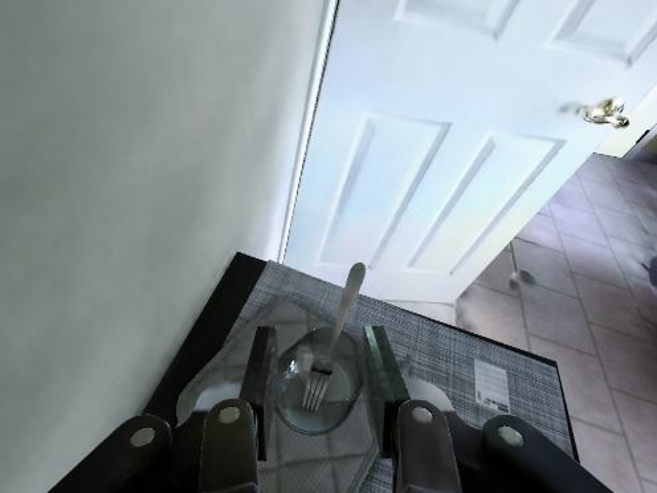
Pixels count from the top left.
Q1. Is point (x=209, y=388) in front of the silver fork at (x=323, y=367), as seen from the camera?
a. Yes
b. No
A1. a

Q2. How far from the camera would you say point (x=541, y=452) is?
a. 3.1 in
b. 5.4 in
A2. a

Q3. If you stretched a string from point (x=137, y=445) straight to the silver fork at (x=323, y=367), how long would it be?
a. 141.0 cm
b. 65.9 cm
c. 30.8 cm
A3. c

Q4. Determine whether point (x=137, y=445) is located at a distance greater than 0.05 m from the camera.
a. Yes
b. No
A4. a

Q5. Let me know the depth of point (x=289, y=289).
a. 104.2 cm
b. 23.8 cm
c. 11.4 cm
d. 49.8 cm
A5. d

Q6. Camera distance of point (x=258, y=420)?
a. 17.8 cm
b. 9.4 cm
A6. b

